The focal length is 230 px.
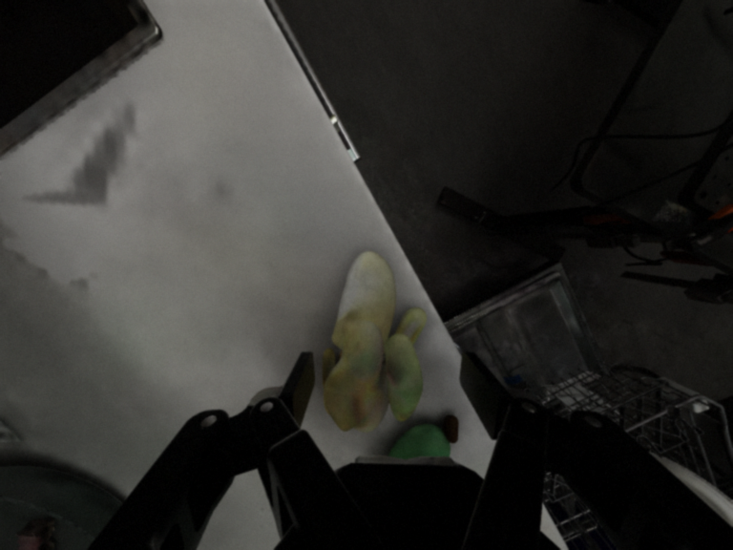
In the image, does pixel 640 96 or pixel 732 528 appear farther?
pixel 640 96

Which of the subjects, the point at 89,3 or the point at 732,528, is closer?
the point at 732,528

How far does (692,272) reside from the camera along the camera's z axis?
111.6 centimetres

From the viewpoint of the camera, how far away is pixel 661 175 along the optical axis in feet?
1.049

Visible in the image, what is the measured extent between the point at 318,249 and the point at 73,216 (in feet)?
0.666

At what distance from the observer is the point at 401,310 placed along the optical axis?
20.7cm

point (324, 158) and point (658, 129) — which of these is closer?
point (324, 158)

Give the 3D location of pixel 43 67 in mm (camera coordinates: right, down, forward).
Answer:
(-233, -150, 163)

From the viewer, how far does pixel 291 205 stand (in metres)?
0.188

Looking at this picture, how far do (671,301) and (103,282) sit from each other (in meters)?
2.016

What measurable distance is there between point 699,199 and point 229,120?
58.1 cm

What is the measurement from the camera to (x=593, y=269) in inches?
43.55

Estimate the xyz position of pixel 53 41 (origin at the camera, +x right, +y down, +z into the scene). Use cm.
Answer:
(-22.2, -16.6, 16.0)

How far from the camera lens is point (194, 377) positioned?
21.7cm

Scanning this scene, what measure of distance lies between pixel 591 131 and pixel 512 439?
4.850 feet

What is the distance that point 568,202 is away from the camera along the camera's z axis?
1044 millimetres

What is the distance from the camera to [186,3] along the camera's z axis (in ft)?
0.528

